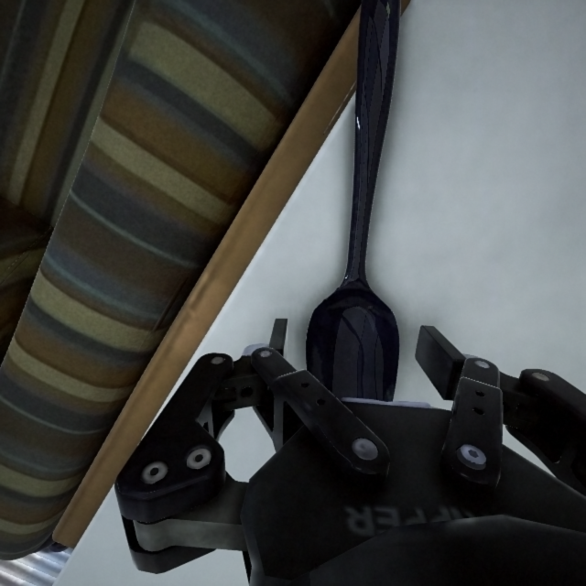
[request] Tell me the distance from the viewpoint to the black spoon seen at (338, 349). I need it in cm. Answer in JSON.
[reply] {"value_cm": 17.1}
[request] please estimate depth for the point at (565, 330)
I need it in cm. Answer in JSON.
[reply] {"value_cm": 17.4}
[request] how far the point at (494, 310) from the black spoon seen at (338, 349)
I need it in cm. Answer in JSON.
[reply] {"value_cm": 9.9}
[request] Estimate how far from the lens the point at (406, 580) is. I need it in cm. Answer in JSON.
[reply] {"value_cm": 3.1}
